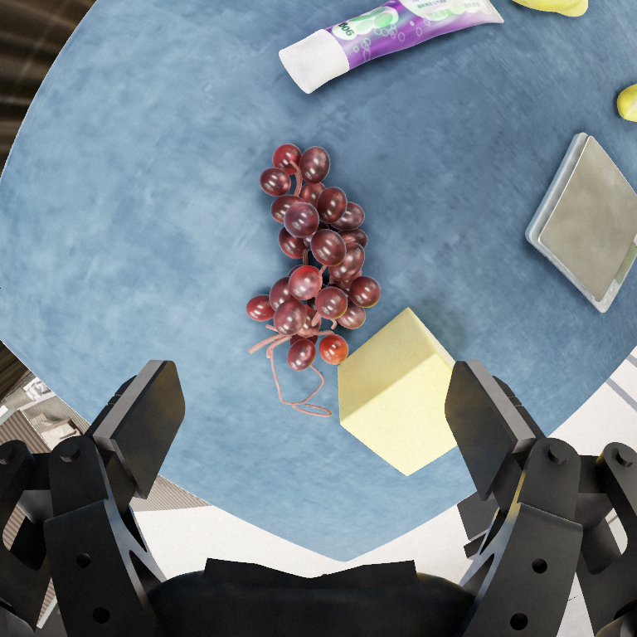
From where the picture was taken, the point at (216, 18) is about 14.8 centimeters away.
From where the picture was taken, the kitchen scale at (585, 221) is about 18.1 centimeters away.
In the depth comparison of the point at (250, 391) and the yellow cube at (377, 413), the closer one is the yellow cube at (377, 413).
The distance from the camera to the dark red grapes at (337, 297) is 17.2 centimeters.
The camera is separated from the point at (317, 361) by 24.6 centimeters.
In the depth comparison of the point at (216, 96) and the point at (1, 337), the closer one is the point at (216, 96).
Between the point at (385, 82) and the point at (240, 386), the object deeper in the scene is the point at (240, 386).
